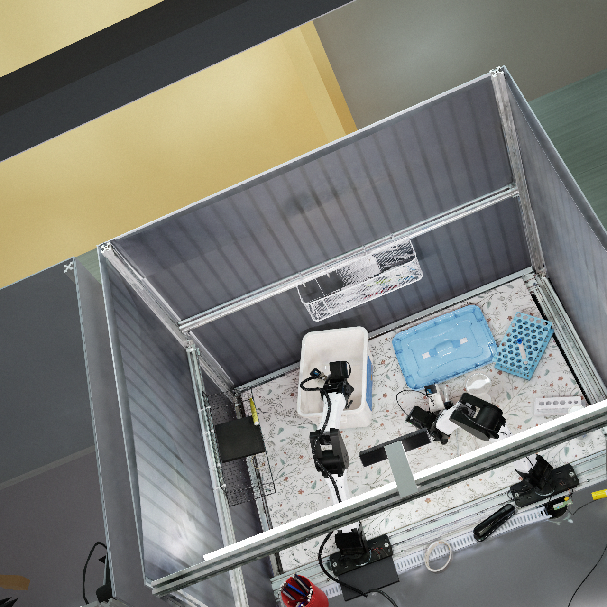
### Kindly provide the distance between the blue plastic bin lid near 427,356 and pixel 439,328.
Measured point to point, the blue plastic bin lid near 427,356 and pixel 439,328 are 0.12 m apart.

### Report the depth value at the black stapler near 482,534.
The camera sees the black stapler near 482,534 at a depth of 2.75 m.

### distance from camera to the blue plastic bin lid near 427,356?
Looking through the camera, the blue plastic bin lid near 427,356 is about 3.18 m away.

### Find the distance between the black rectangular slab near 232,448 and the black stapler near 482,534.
As the crow flies, the black rectangular slab near 232,448 to the black stapler near 482,534 is 0.82 m.

